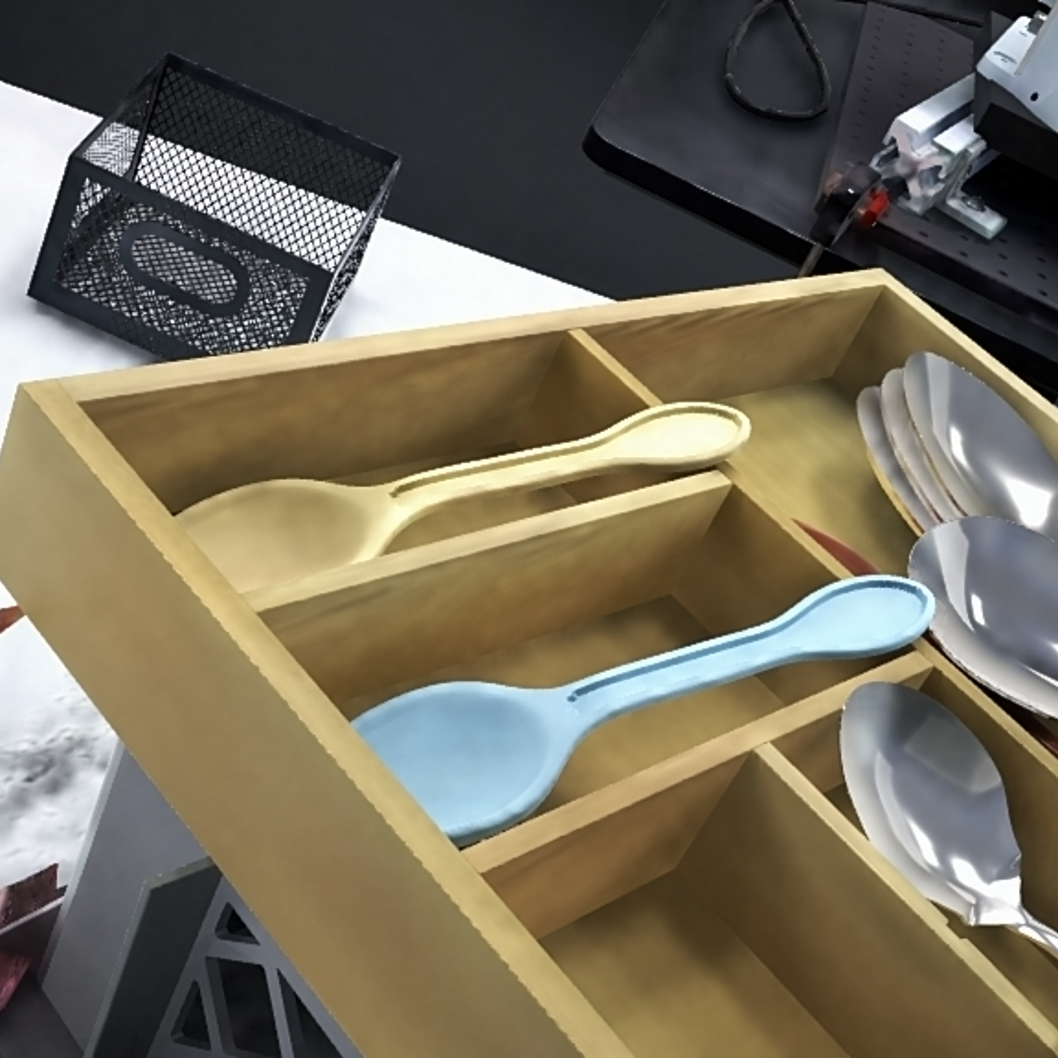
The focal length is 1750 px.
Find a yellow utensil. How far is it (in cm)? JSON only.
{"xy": [298, 540], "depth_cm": 37.0}
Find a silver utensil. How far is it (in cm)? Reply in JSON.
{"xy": [897, 763], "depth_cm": 36.2}
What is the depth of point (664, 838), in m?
0.332
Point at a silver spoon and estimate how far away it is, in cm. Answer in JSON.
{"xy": [1049, 614], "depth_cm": 45.4}
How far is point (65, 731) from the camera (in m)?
0.481
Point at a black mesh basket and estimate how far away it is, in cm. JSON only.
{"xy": [303, 329], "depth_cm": 61.6}
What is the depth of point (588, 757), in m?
0.367
